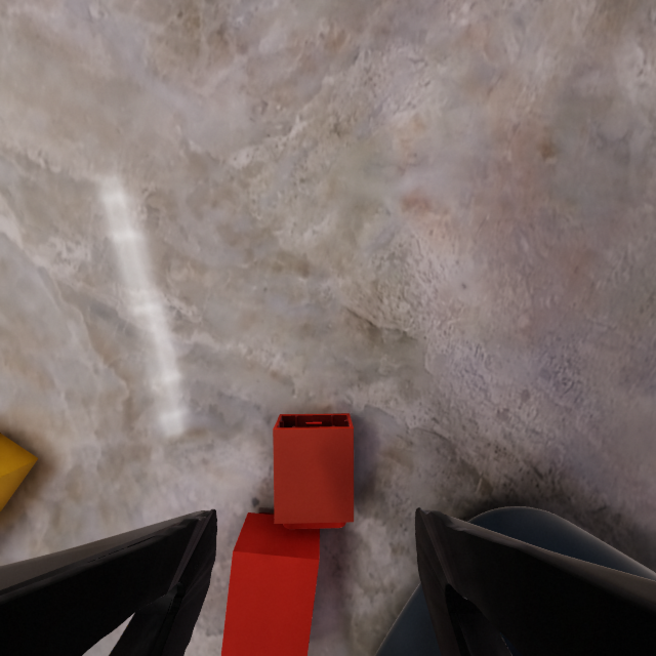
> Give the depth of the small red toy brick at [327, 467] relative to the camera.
0.103 meters
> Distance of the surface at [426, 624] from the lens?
0.098 meters
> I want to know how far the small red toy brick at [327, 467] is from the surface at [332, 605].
0.077 meters
